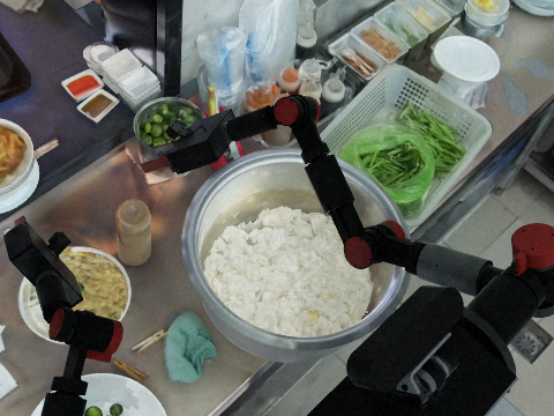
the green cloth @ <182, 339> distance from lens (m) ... 1.61
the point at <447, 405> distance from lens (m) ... 1.02
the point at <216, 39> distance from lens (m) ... 1.74
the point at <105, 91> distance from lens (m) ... 1.88
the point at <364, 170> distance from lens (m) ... 1.75
